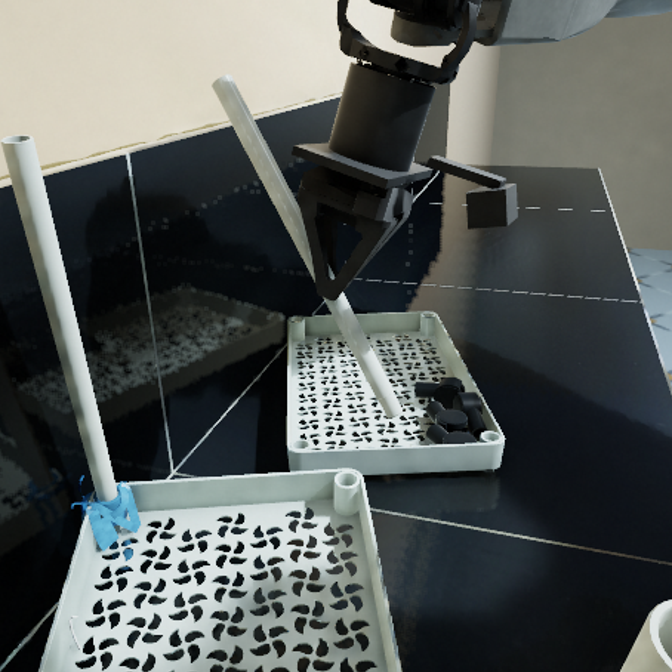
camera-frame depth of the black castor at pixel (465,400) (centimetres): 67.0
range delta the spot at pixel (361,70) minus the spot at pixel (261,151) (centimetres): -6.2
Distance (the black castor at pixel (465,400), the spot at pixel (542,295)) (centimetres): 45.8
